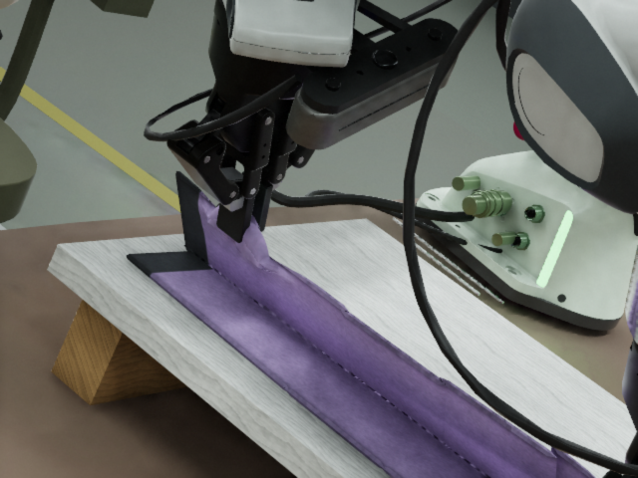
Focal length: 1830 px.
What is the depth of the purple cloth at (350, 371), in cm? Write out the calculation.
Real size ≈ 6.4 cm
Edge pixels: (316, 417), (379, 333)
Size in pixels = √((379 − 316)² + (417 − 333)²) = 105 px
Depth = focal length × real size ÷ size in pixels = 1830 × 6.4 ÷ 105 = 111.5 cm
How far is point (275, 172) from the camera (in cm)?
112.5
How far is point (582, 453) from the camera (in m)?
0.890
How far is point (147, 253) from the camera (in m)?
1.215
